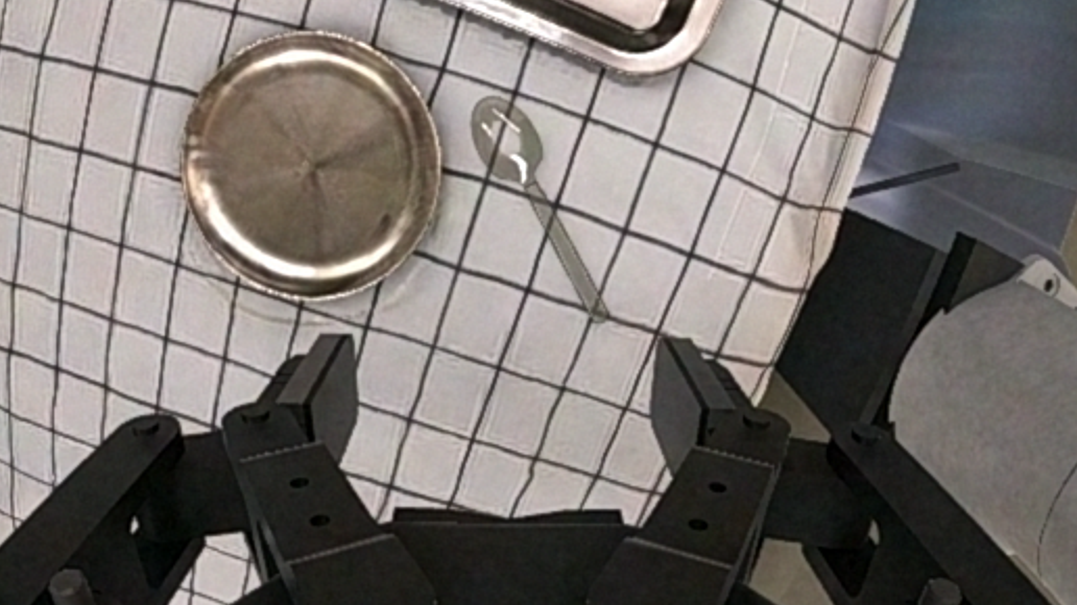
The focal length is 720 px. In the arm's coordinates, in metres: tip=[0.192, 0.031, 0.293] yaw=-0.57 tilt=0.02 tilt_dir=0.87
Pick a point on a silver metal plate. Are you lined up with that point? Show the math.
Silver metal plate: at (324, 126)
Going straight down, the gripper lands at: (502, 205)
Error right in the image ≈ -0.090 m
Error up in the image ≈ 0.042 m
Image right, in the arm's axes = (cos(yaw), sin(yaw)) = (cos(-0.57), sin(-0.57)) = (0.842, -0.540)
Image up, in the arm's axes = (-sin(yaw), cos(yaw)) = (0.540, 0.842)
Move = error right × image right + error up × image up = -0.090 × (0.842, -0.540) + 0.042 × (0.540, 0.842) = (-0.053, 0.084) m
Target = tip + move = (0.192, 0.031) + (-0.053, 0.084) = (0.139, 0.115) m
Length of the move = √((-0.053)² + 0.084²) = 0.099 m
Lined up (within 0.02 m)? 0.099 ≥ 0.02, so no
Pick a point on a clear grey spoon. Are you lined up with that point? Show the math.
Clear grey spoon: at (579, 278)
Going straight down, the gripper lands at: (502, 205)
Error right in the image ≈ 0.041 m
Error up in the image ≈ -0.038 m
Image right, in the arm's axes = (cos(yaw), sin(yaw)) = (cos(-0.57), sin(-0.57)) = (0.842, -0.540)
Image up, in the arm's axes = (-sin(yaw), cos(yaw)) = (0.540, 0.842)
Move = error right × image right + error up × image up = 0.041 × (0.842, -0.540) + (-0.038) × (0.540, 0.842) = (0.014, -0.054) m
Target = tip + move = (0.192, 0.031) + (0.014, -0.054) = (0.206, -0.023) m
Length of the move = √(0.014² + (-0.054)²) = 0.056 m
Lined up (within 0.02 m)? 0.056 ≥ 0.02, so no
